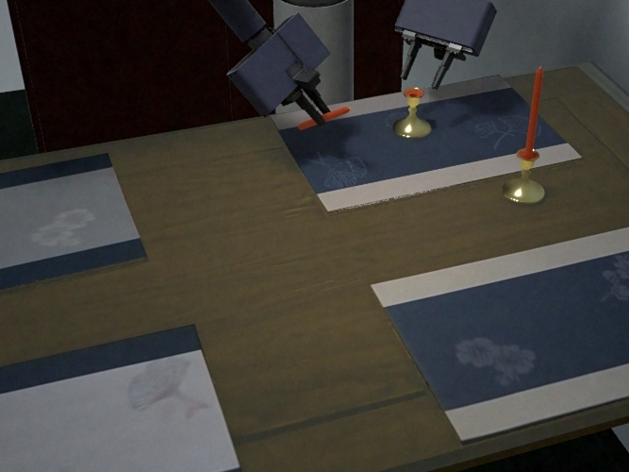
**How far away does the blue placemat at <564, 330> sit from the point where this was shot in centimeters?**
~134 cm.

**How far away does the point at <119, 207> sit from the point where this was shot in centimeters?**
~157 cm.

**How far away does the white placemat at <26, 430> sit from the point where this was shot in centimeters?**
~121 cm.

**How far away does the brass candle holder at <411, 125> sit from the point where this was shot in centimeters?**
~172 cm.

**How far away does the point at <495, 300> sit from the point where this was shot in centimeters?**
~139 cm.

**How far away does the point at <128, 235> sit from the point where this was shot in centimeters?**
~151 cm.

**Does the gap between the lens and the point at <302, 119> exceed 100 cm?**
Yes.

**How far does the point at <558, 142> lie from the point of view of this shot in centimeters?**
~171 cm.

